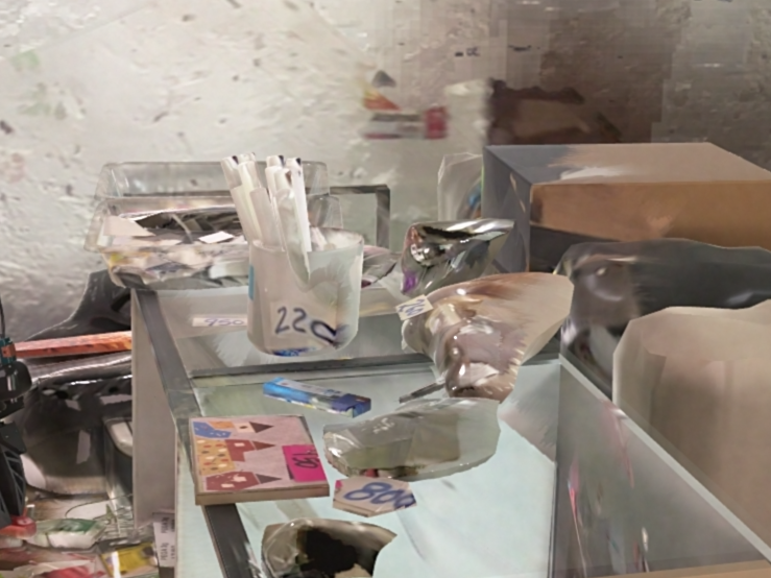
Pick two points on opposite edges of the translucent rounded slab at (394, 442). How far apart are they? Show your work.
Real span ≈ 10.9 cm
Edges: (323, 449), (500, 432)
Span in pixels = sqrt((500 - 323)^2 + (449 - 432)^2) = 178 px
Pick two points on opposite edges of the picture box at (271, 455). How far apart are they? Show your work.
Real span ≈ 7.4 cm
Edges: (192, 461), (318, 452)
Span in pixels = sqrt((318 - 192)^2 + (461 - 452)^2) = 126 px
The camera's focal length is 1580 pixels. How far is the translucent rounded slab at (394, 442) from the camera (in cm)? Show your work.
Distance = focal length * real span / span in pixels = 1580 * 10.9 / 178 = 96.8 cm
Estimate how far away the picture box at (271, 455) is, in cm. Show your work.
Distance = focal length * real span / span in pixels = 1580 * 7.4 / 126 = 92.8 cm
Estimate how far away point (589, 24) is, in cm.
223.1
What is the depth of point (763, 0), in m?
2.296
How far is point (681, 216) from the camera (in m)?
1.556
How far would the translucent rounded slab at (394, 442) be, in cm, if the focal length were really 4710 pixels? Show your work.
Distance = focal length * real span / span in pixels = 4710 * 10.9 / 178 = 288.4 cm
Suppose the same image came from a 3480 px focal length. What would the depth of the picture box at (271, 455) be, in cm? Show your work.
Distance = focal length * real span / span in pixels = 3480 * 7.4 / 126 = 204.4 cm
